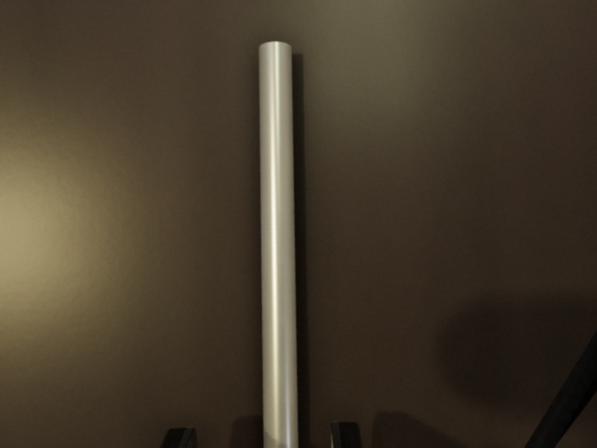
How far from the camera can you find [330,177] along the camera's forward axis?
18.5cm

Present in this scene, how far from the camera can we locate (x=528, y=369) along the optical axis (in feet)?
0.58

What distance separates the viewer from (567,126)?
18.4 cm

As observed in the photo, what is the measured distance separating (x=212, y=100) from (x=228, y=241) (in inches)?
1.71

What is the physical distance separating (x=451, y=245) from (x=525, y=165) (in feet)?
0.11

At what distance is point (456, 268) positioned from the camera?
0.18m

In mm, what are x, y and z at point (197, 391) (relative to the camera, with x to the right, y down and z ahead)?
(-30, 49, 181)

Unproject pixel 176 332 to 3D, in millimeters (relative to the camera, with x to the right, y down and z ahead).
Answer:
(-36, 32, 183)

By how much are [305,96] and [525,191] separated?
2.81 inches

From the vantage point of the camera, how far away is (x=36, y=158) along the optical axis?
7.44 inches

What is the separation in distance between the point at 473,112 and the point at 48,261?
5.34 inches

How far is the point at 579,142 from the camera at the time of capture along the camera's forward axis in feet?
0.60

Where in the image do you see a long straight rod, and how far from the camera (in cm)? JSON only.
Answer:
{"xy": [284, 330], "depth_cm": 17.2}

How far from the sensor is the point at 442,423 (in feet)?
0.58

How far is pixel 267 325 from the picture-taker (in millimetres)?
173
